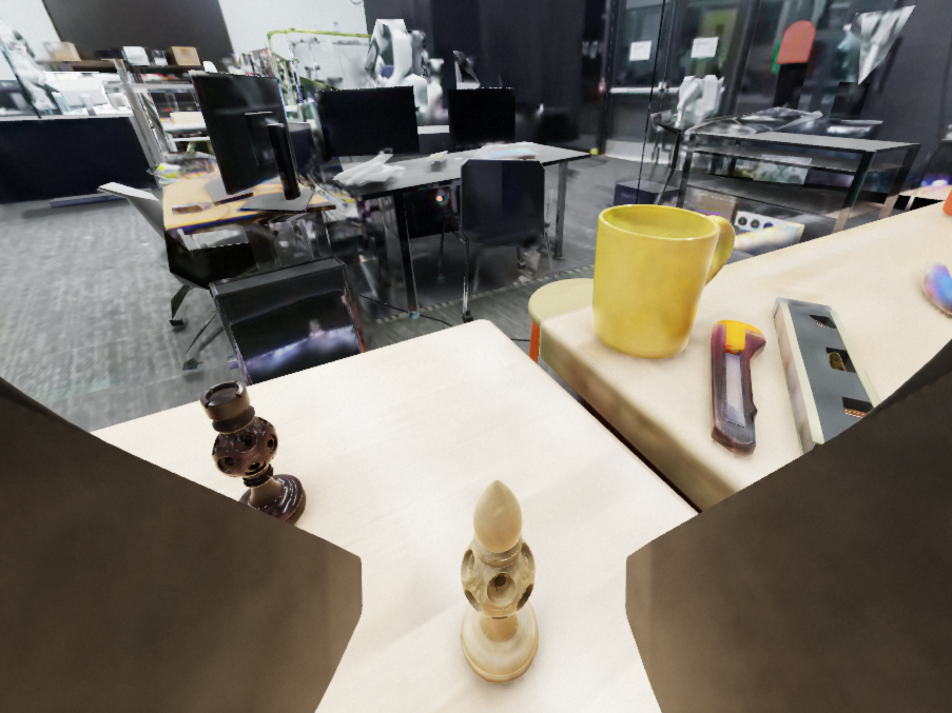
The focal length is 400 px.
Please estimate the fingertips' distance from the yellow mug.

23.9cm

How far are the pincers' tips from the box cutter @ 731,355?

27.7cm

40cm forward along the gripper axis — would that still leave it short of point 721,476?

No

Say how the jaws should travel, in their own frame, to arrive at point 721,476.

Right 12.1cm / down 4.9cm / forward 14.4cm

